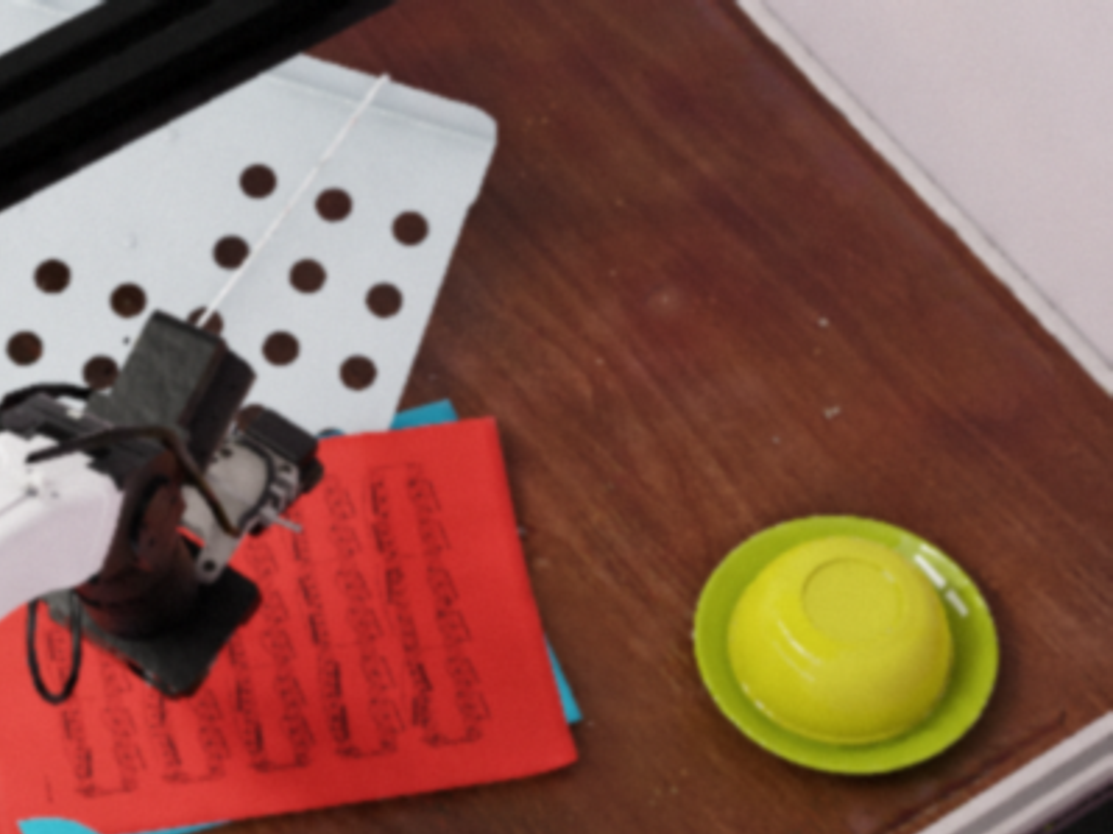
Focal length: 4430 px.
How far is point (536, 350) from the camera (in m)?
2.396
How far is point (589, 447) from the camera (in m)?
2.361
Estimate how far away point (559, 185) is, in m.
2.458
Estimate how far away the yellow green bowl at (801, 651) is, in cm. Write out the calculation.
Physical size ≈ 11.0 cm
Edge pixels: (767, 567), (920, 720)
Size in the image = √((920 − 767)² + (720 − 567)²) = 216 px
Distance from the camera = focal length × physical size ÷ size in the image = 4430 × 11.0 ÷ 216 = 225.6 cm
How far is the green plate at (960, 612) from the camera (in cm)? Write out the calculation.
Physical size ≈ 15.5 cm
Edge pixels: (694, 644), (995, 644)
Size in the image = 995 − 694 = 301 px
Distance from the camera = focal length × physical size ÷ size in the image = 4430 × 15.5 ÷ 301 = 228.1 cm
